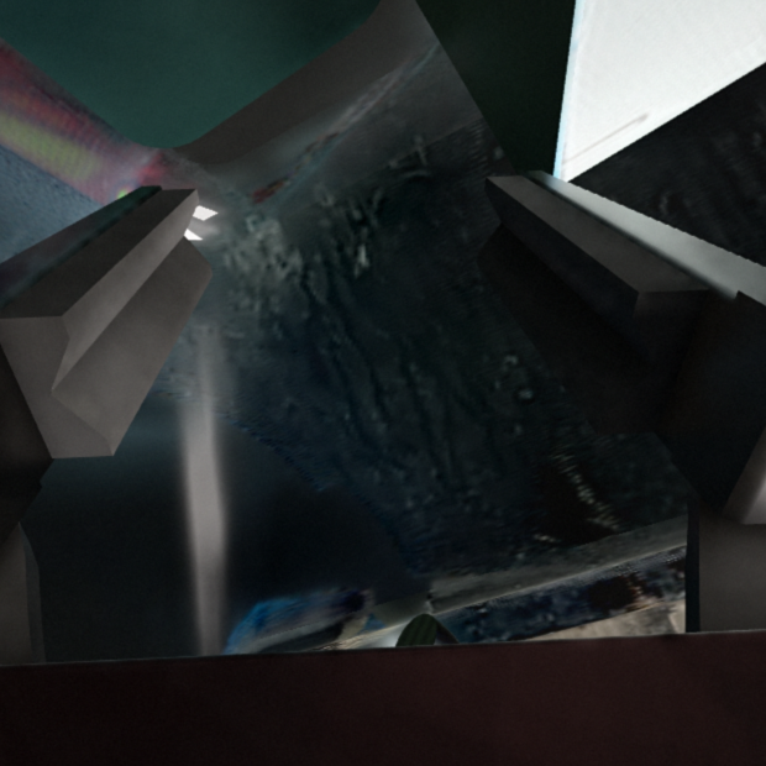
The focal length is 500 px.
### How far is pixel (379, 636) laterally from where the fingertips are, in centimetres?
Right by 1.9 cm.

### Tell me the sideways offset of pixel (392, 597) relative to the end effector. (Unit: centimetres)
Right by 2.4 cm.

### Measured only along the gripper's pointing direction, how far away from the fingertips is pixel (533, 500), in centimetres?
4.6 cm.

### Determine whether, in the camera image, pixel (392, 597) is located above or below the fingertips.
Below.

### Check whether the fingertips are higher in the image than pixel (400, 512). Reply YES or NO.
YES.

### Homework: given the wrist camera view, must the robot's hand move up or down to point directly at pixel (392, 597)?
Down.

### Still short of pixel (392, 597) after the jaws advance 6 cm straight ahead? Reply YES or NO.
NO.

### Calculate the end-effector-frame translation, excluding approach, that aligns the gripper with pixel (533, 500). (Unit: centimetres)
Right by 8.9 cm / down by 14.3 cm.

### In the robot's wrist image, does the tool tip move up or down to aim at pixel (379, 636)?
Down.

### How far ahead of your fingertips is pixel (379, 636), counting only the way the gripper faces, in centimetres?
3.3 cm.

